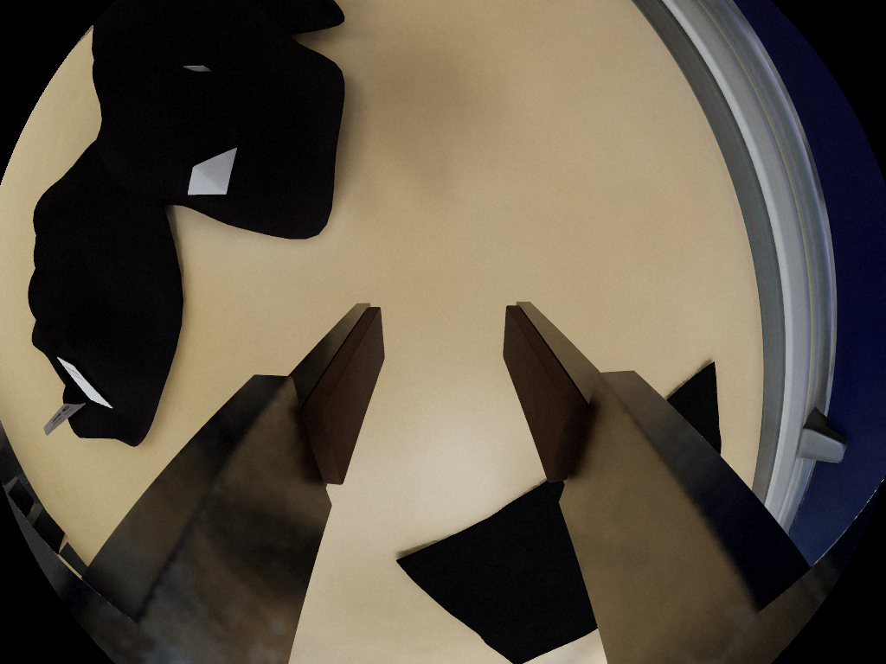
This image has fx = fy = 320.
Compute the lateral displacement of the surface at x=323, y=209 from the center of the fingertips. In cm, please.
Left: 6.2 cm
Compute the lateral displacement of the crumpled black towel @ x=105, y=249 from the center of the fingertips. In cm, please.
Left: 19.8 cm
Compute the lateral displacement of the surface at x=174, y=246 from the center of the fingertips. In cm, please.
Left: 15.6 cm
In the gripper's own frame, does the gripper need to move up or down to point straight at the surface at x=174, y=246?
Up
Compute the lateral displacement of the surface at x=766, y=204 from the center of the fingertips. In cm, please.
Right: 29.5 cm
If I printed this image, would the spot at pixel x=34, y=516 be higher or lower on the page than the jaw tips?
Lower
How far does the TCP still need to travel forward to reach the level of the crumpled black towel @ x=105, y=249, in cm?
Approx. 4.1 cm
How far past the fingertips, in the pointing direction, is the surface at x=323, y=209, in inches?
Approx. 3.3 in
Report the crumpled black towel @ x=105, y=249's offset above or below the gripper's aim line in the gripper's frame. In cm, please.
Up: 3.6 cm
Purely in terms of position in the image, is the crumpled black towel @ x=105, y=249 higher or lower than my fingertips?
Higher
